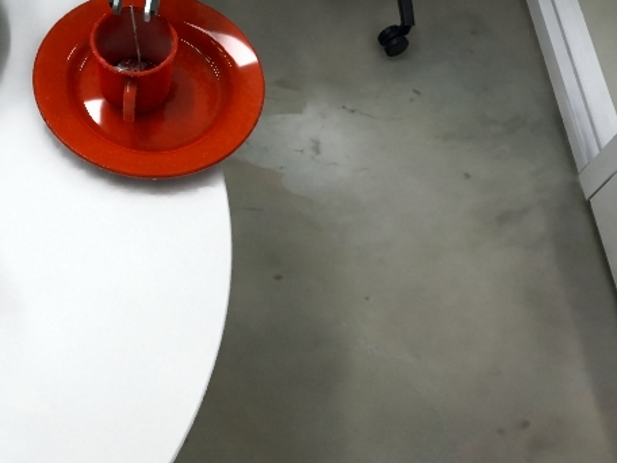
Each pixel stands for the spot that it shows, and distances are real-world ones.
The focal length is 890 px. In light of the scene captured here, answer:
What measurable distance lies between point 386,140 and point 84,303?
116.9cm

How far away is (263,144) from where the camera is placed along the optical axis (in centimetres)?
189.1

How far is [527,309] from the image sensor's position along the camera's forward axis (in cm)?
183.9

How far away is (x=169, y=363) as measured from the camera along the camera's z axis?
34.79 inches

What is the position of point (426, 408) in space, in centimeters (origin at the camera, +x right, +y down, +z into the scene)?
(22.4, 33.4, 170.1)

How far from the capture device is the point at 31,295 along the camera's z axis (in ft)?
2.908

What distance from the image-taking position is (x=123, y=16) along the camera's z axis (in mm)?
966

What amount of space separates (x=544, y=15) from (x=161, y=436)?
1.654 m

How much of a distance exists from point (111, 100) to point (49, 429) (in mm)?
363

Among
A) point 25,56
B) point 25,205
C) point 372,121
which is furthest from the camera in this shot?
point 372,121

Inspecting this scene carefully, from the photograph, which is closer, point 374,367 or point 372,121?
point 374,367

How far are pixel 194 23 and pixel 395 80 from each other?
1.045 m

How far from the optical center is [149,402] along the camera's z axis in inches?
33.96

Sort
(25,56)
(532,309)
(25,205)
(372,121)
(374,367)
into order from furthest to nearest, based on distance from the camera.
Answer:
(372,121) > (532,309) > (374,367) > (25,56) > (25,205)

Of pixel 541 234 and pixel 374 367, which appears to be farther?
pixel 541 234

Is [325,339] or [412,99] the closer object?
[325,339]

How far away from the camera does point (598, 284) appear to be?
74.81 inches

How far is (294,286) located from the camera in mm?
1758

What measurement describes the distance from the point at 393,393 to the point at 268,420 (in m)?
0.246

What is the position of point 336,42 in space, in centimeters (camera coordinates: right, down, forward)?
(6.5, -43.9, 205.5)

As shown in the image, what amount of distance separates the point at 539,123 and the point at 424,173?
13.21 inches

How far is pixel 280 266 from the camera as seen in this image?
1.772 m

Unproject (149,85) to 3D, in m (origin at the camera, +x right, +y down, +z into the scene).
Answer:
(-0.172, -0.157, 0.955)
